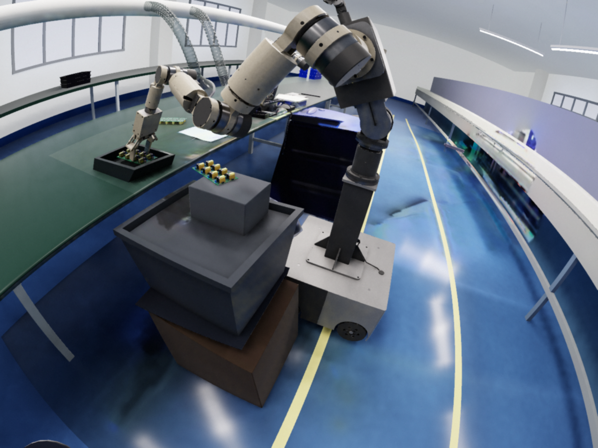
Operator: what is distance between the dark grey tub at column 248, row 236 and the circuit board at column 214, row 171
Robot: 9.0 in
Operator: depth of the spot at column 397, row 264
Robot: 69.5 in
Operator: Can you tell how far the dark grey tub at column 248, row 236 is from the camera?
Robot: 30.9 in
Operator: Is the distance from the camera to the spot at column 176, row 212 smaller than the distance from the camera to the spot at column 329, row 270? Yes or no?
Robot: yes
Operator: Find the distance between the brown carton at column 239, row 366 and the camera.
Robot: 29.8 in
Operator: I'm trying to figure out if the spot at column 44, row 304 or the circuit board at column 214, row 171 is closer to the camera. Which?
Robot: the circuit board at column 214, row 171
Operator: Tell which is farther away: the spot at column 373, row 115 or the spot at column 239, row 262.
Robot: the spot at column 373, row 115
